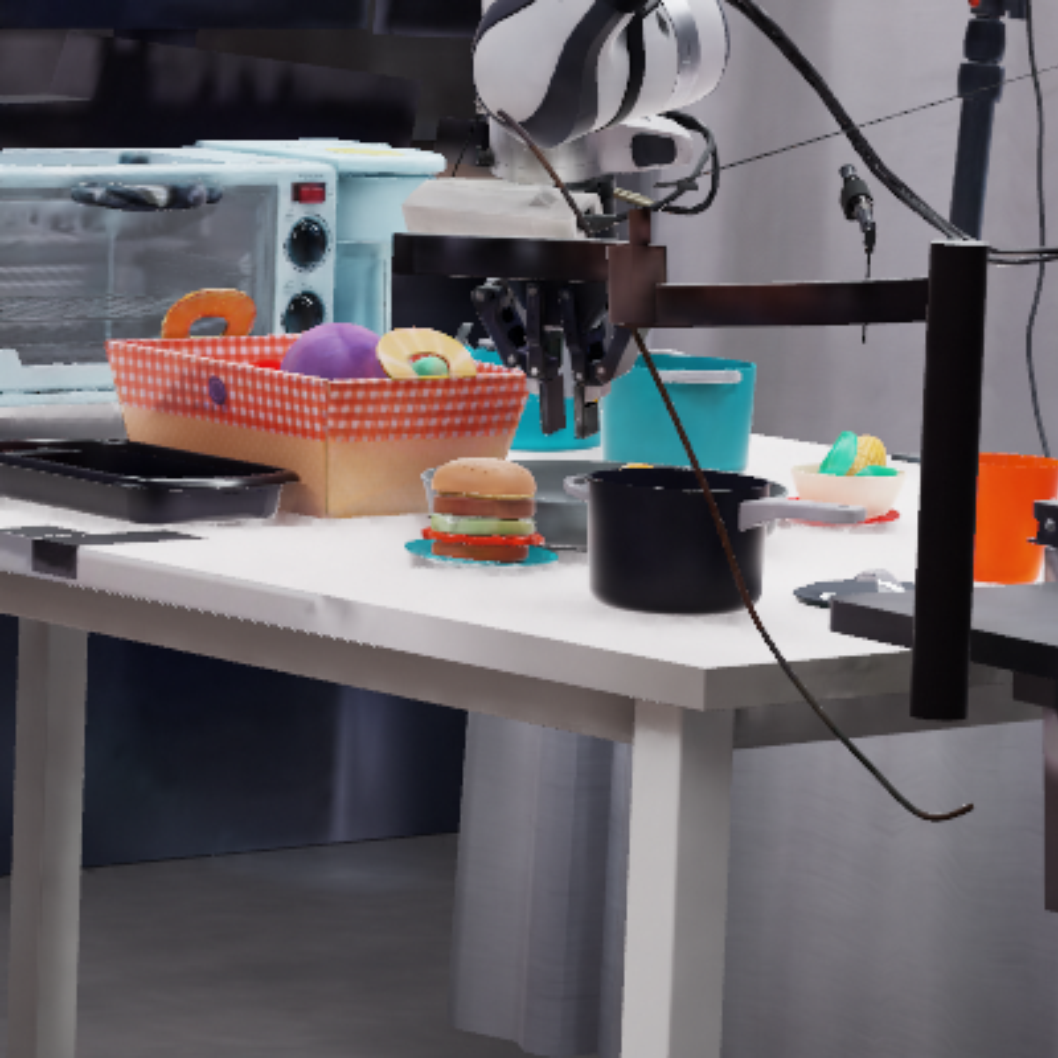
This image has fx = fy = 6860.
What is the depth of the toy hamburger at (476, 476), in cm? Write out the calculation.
Physical size ~ 6.5 cm
Opposite edges: (433, 476), (533, 476)
Size in pixels = 533 - 433 = 100 px
Distance = focal length * physical size / size in pixels = 6860 * 6.5 / 100 = 445.9 cm
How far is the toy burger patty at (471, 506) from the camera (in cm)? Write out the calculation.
Physical size ~ 6.5 cm
Opposite edges: (433, 504), (534, 511)
Size in pixels = sqrt((534 - 433)**2 + (511 - 504)**2) = 101 px
Distance = focal length * physical size / size in pixels = 6860 * 6.5 / 101 = 441.5 cm
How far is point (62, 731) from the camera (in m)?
5.921
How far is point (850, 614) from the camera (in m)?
4.046
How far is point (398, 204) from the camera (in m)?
5.246
